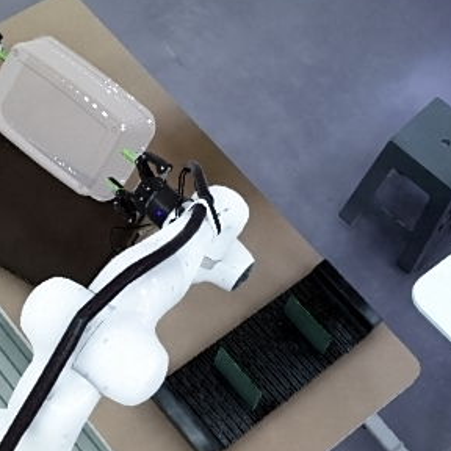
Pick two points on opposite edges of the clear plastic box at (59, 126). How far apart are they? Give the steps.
Actual size ≈ 22.3 cm
Edge pixels: (34, 161), (101, 72)
Apparent size = sqrt((101 - 34)^2 + (161 - 72)^2) = 111 px
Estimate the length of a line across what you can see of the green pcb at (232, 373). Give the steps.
Actual size ≈ 11.9 cm
Edge pixels: (217, 355), (257, 402)
Apparent size = sqrt((257 - 217)^2 + (402 - 355)^2) = 62 px
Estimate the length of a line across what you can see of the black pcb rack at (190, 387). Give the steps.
Actual size ≈ 17.8 cm
Edge pixels: (239, 325), (294, 394)
Apparent size = sqrt((294 - 239)^2 + (394 - 325)^2) = 88 px
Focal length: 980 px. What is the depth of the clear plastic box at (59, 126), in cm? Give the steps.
Depth = focal length * actual size / apparent size = 980 * 22.3 / 111 = 196.9 cm
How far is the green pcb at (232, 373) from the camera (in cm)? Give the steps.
Depth = focal length * actual size / apparent size = 980 * 11.9 / 62 = 188.1 cm
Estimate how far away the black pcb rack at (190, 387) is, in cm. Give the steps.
Depth = focal length * actual size / apparent size = 980 * 17.8 / 88 = 198.2 cm
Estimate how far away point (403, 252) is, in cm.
319.4
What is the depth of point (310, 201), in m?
3.327
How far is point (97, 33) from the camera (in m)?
2.318
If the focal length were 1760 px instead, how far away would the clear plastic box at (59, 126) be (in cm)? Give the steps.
Depth = focal length * actual size / apparent size = 1760 * 22.3 / 111 = 353.6 cm
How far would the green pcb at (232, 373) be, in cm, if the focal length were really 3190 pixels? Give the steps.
Depth = focal length * actual size / apparent size = 3190 * 11.9 / 62 = 612.3 cm
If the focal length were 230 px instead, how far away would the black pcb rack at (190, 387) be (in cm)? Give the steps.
Depth = focal length * actual size / apparent size = 230 * 17.8 / 88 = 46.5 cm
